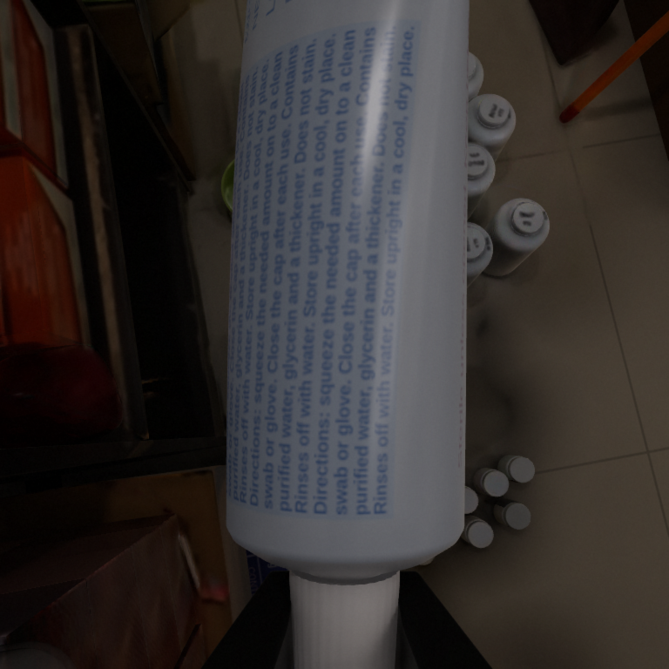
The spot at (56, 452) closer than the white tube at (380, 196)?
nope
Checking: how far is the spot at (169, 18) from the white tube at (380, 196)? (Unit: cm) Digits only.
90
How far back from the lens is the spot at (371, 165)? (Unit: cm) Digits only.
8
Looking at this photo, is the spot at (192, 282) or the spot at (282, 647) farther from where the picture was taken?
spot at (192, 282)
